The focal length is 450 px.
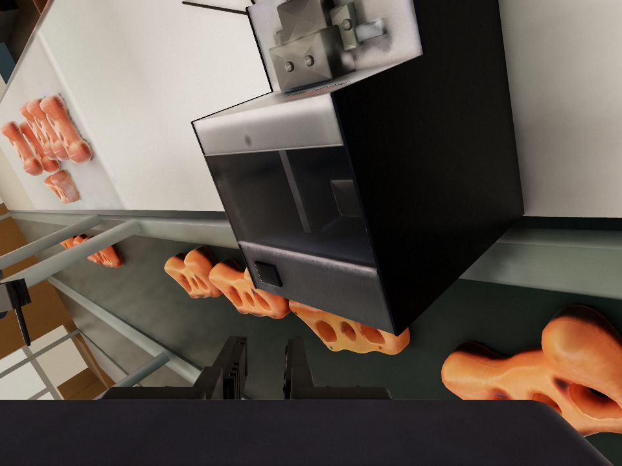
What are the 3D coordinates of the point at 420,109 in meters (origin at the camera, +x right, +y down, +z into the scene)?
(0.052, -0.059, 0.215)

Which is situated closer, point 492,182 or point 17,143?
point 492,182

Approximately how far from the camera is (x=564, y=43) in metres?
0.240

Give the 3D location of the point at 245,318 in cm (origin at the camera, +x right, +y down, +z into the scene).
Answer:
(-11.0, 14.3, 74.3)

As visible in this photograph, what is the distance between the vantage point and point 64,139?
3.052 ft

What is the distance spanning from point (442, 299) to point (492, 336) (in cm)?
4.9

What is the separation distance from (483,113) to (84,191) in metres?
1.100

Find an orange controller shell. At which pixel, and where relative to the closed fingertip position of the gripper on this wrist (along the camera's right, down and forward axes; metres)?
[82, 153], offset (-0.451, -0.214, 0.723)

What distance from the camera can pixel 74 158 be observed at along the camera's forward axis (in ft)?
2.957

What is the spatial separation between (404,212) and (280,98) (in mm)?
88

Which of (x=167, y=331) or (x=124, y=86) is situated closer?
(x=124, y=86)

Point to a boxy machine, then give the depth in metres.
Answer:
[405,182], 0.213 metres

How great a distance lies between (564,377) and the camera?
0.991ft

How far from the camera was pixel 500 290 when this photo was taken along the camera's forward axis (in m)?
0.346

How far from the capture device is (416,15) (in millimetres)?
209

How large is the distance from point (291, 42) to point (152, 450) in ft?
0.716

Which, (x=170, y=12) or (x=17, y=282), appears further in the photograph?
(x=170, y=12)

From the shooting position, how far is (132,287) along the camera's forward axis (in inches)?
48.82

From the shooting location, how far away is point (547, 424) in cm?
9.4
